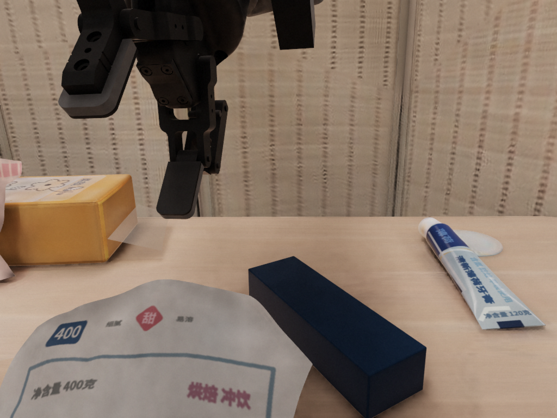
Input: Say the depth of the dark blue box at pixel <386, 376>. A rough figure will do. Say it as you would aloud.
Output: twenty-four centimetres
Input: Work out how far pixel <39, 265> is from the camera's viewpoint. A rough figure will do. Say it as you would aloud.
Output: forty-five centimetres
Input: 30 centimetres: is pixel <541, 181> farther than that from the camera?
Output: yes
